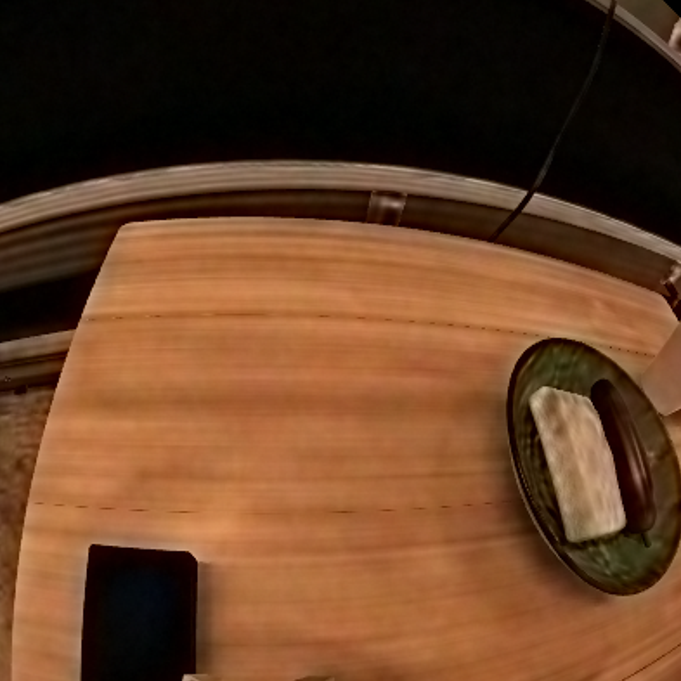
Answer this for the image: point [394, 99] closer to the camera than the white sponge located at [574, 423]?
Answer:
no
Please report the distance between the lens and point [515, 175]. (Unit: centimetres) Just the number.
Answer:
68.5
depth of point [255, 317]
(Unit: centimetres) Just the number.
Answer:
30.6
Can you tell me whether point [472, 47] or point [174, 347] is closer to the camera?
Answer:
point [174, 347]
What distance is point [557, 227] from the camera at (centimetres)? Just the number.
Answer:
60.2
Say how far point [174, 347] is from the white sponge located at [574, 423]. (Unit: centimetres) Just the number.
Answer:
29.5
